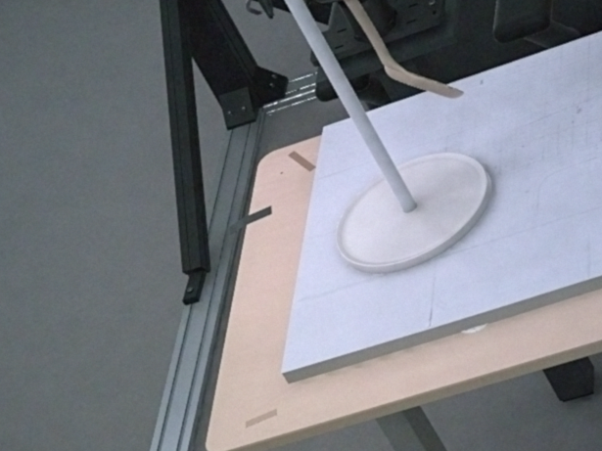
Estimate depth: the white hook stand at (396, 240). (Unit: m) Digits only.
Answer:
3.25
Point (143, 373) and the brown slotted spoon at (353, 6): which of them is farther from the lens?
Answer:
point (143, 373)
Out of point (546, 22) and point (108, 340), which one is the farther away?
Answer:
point (108, 340)
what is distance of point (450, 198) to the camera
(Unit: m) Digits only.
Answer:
3.26
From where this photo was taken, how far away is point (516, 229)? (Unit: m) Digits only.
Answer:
3.17
